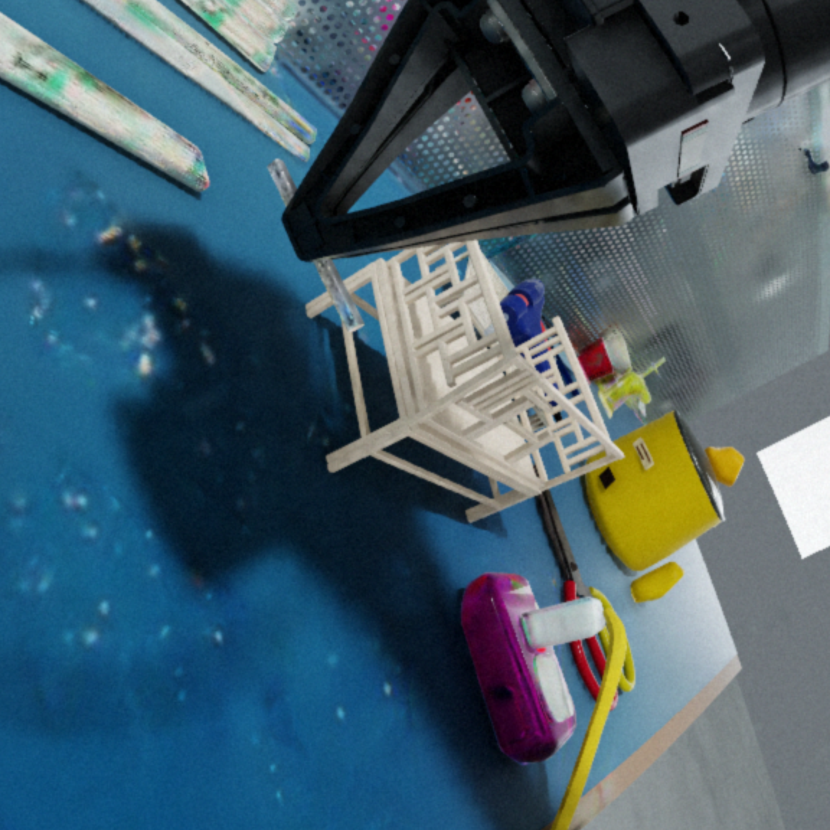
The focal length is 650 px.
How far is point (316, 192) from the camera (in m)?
0.151
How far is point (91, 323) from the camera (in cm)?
19.5
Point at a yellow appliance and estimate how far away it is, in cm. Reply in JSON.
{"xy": [660, 516], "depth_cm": 64.4}
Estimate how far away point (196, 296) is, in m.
0.256
